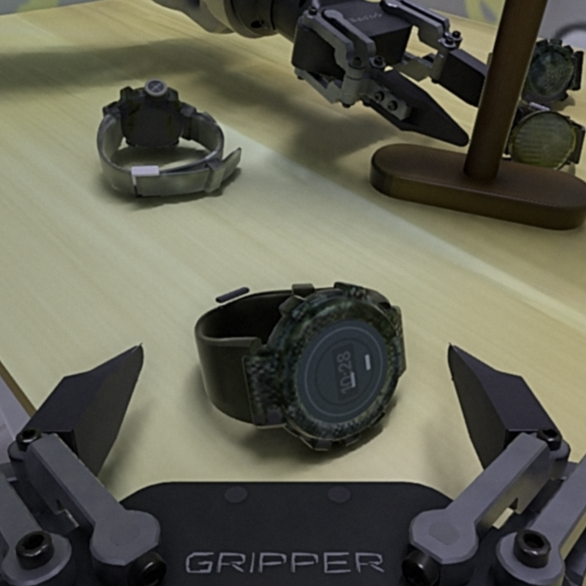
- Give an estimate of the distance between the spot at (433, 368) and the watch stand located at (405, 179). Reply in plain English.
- About 5 inches, straight-line.
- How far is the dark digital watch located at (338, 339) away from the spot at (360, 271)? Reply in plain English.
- roughly 4 inches
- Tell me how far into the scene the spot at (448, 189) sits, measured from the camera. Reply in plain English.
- The spot at (448, 189) sits about 12 inches away.
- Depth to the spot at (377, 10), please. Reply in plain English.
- The camera is 14 inches from the spot at (377, 10).
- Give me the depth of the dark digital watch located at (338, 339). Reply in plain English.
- Looks like 7 inches.
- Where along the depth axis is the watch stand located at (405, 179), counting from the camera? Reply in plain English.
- That's 12 inches.
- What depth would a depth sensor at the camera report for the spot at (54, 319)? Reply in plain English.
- Depth: 9 inches.
